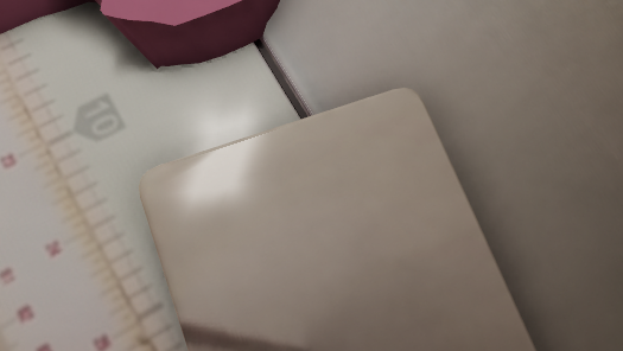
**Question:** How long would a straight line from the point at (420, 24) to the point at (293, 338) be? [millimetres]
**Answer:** 94

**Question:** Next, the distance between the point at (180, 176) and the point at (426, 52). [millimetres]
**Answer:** 76

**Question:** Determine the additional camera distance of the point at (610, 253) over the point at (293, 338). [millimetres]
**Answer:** 26

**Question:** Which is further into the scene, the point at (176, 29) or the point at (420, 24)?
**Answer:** point at (420, 24)

